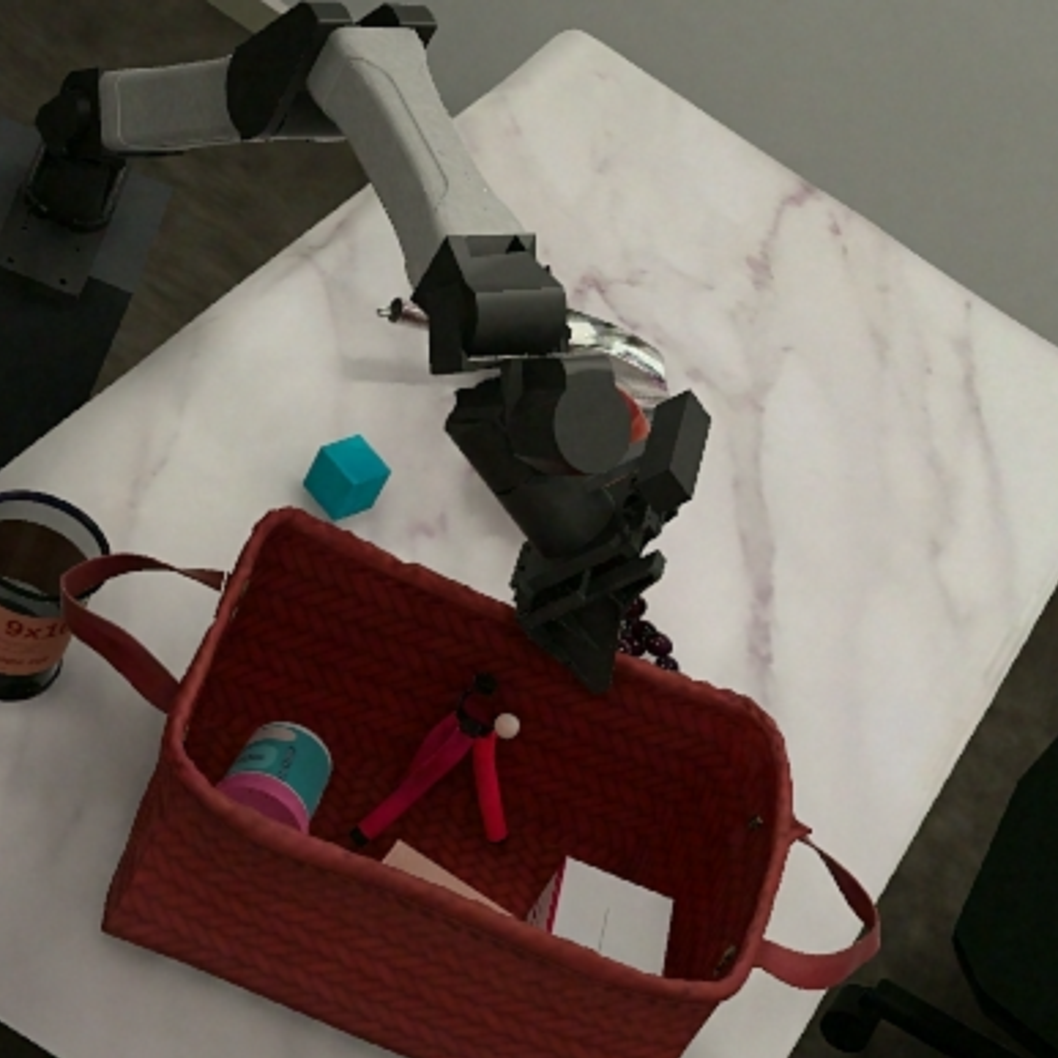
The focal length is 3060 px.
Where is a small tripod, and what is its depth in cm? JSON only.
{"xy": [452, 742], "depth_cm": 195.1}
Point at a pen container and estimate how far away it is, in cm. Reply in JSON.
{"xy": [12, 539], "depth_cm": 194.0}
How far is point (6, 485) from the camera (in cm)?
208.1
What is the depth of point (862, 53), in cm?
351.6
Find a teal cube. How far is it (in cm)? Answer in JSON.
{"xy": [334, 477], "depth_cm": 215.6}
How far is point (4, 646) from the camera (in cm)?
189.1
